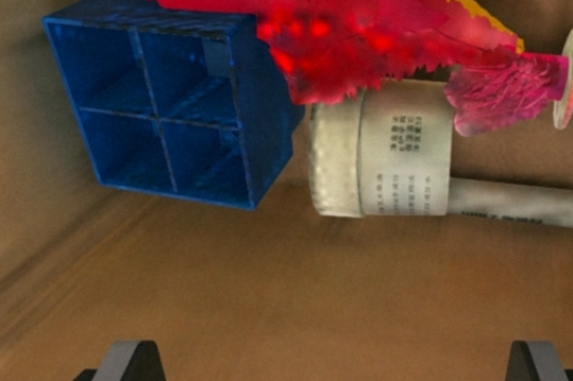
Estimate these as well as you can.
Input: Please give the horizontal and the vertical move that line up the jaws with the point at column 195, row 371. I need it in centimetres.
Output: 4.4 cm to the left and 3.9 cm down
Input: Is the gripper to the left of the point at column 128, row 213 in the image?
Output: No
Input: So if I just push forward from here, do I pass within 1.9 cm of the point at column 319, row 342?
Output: No
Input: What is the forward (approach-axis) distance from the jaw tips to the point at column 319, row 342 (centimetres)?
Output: 4.4 cm
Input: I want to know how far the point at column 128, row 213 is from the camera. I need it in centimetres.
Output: 22.8 cm
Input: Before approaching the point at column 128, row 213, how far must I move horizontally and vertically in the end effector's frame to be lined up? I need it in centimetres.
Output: 9.2 cm to the left and 3.3 cm down
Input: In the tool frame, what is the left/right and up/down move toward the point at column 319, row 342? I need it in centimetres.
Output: 0.8 cm to the left and 3.8 cm down
